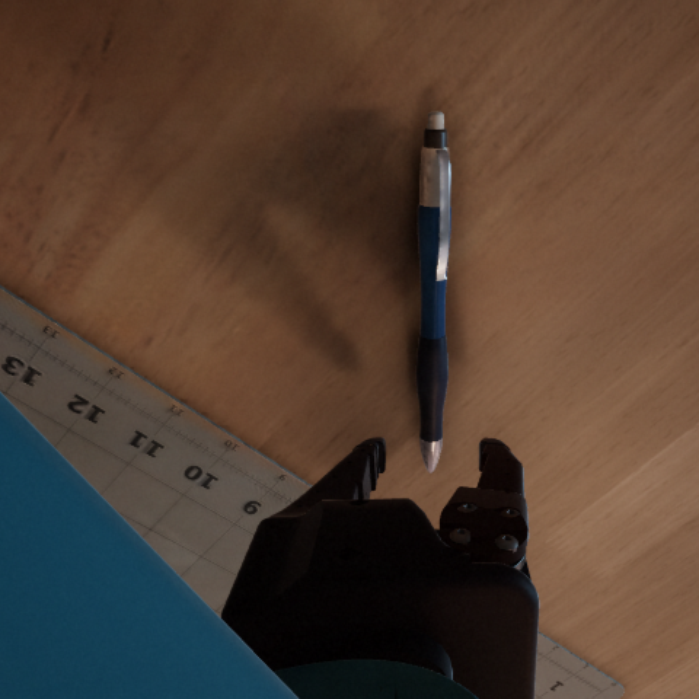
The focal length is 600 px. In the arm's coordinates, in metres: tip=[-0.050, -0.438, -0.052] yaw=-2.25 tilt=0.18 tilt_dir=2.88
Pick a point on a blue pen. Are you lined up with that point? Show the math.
Blue pen: at (430, 344)
Going straight down, the gripper lands at: (418, 409)
Offset right in the picture ≈ 0.004 m
Offset up in the picture ≈ 0.035 m
Picture right, in the arm's axes = (cos(yaw), sin(yaw)) = (cos(-2.25), sin(-2.25)) = (-0.628, -0.778)
Picture up, in the arm's axes = (-sin(yaw), cos(yaw)) = (0.778, -0.628)
Move = offset right · picture right + offset up · picture up = 0.004 · (-0.628, -0.778) + 0.035 · (0.778, -0.628) = (0.025, -0.025) m
Goal = tip + move = (-0.050, -0.438) + (0.025, -0.025) = (-0.025, -0.463) m
Distance to move = √(0.025² + (-0.025)²) = 0.035 m
Lined up (within 0.02 m)? 0.035 ≥ 0.02, so no
